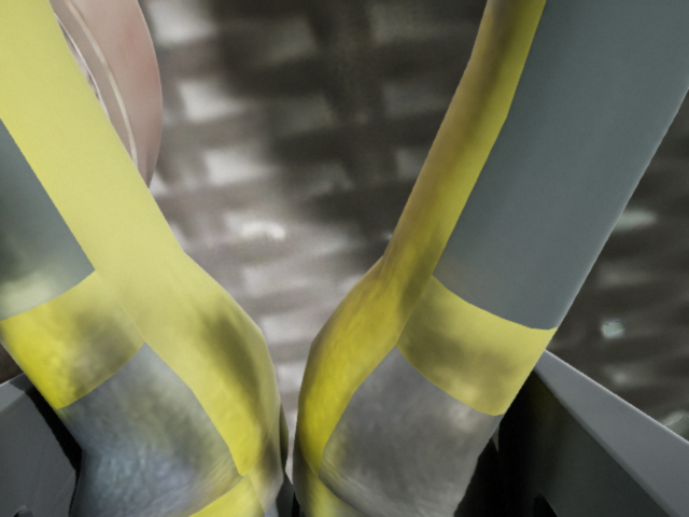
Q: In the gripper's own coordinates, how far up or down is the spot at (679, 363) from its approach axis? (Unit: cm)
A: down 6.3cm
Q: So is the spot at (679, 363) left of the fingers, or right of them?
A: right
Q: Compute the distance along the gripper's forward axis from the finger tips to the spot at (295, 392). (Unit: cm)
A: about 9.8cm
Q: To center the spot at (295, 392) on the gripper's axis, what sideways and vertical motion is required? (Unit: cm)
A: left 0.7cm, down 8.2cm
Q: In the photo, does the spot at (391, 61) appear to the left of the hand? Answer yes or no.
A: no
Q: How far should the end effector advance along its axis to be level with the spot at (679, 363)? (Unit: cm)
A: about 8.8cm
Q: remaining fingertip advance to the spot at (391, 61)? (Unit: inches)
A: about 3.5in
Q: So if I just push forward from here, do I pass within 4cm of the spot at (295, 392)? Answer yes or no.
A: no
